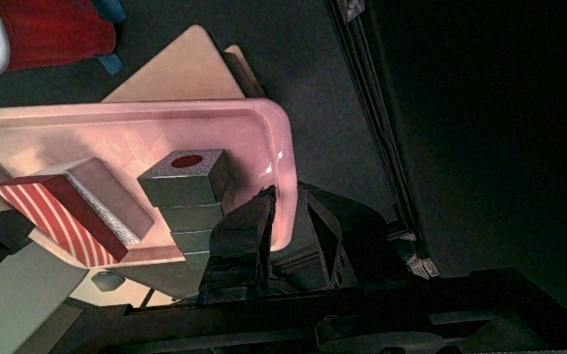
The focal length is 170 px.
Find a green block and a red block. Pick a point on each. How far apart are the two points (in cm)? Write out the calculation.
Green block: pixel (201, 169), depth ≈ 9.6 cm
Red block: pixel (57, 197), depth ≈ 9.5 cm
Offset across the image ≈ 8.3 cm
Depth offset = 9.6 - 9.5 = 0.1 cm
Straight-line distance = √(offset across the image² + depth offset²) = √(8.3² + 0.1²) = 8.3 cm
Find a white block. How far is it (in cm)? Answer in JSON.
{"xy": [128, 216], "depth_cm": 13.1}
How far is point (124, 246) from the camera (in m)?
0.134
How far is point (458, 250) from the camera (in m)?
0.239
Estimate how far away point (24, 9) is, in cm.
11.4
